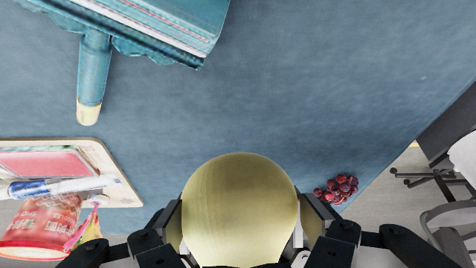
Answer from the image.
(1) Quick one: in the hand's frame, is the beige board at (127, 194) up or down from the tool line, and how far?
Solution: The gripper's vertical error to the beige board at (127, 194), expressed in its own frame, is 12.2 centimeters down.
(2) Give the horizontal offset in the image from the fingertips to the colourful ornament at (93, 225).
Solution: The left-right offset of the colourful ornament at (93, 225) with respect to the end effector is 28.3 centimeters left.
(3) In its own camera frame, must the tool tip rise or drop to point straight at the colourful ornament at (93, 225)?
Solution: To line up on the colourful ornament at (93, 225), the camera view shows the gripper should go down.
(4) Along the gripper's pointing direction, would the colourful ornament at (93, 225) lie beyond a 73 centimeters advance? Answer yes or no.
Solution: No.
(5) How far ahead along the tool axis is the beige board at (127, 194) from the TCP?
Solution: Projected onto the approach axis, the distance from the fingertips to the beige board at (127, 194) comes to 33.5 centimeters.
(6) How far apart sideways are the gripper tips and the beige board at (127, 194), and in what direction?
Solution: In the left-right direction, the beige board at (127, 194) is displaced from the claw by 23.1 centimeters left.
